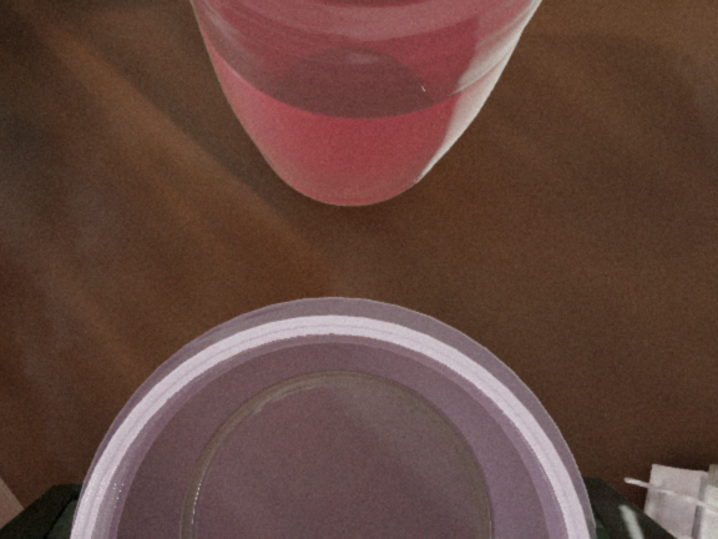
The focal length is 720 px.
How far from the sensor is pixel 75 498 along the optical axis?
0.314 ft

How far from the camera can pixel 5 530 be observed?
0.09 metres

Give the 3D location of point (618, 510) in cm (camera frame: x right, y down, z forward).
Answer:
(3.2, 3.0, 9.0)

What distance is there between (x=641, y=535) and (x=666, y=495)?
0.11 meters

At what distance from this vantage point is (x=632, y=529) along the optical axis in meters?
0.09

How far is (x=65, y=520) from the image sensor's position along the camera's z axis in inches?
3.52

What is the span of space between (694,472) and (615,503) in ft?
0.33

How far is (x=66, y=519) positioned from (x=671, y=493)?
131mm

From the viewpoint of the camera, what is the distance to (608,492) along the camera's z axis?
0.09 m

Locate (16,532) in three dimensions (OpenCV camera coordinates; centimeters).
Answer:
(-4.1, 3.1, 8.5)

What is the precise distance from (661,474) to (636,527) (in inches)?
4.38

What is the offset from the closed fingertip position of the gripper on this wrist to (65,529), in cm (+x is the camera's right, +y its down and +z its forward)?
(-3.3, 0.1, -1.2)

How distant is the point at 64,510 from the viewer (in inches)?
3.61

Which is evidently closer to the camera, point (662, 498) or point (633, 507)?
point (633, 507)

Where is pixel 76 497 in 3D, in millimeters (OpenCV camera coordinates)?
(-38, 30, 96)

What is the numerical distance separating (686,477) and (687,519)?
0.01 metres

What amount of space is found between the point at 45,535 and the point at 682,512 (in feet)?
0.49

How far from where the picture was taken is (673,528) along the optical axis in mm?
177

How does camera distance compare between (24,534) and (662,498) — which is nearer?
(24,534)

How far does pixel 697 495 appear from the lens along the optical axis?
0.569ft

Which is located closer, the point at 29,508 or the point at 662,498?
the point at 29,508

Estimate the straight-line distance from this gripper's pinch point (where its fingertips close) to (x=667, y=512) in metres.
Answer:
0.12

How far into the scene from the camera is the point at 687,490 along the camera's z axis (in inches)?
7.00

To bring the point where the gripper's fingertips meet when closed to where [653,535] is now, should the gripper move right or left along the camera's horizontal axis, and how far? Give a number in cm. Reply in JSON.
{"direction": "right", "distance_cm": 3.8}
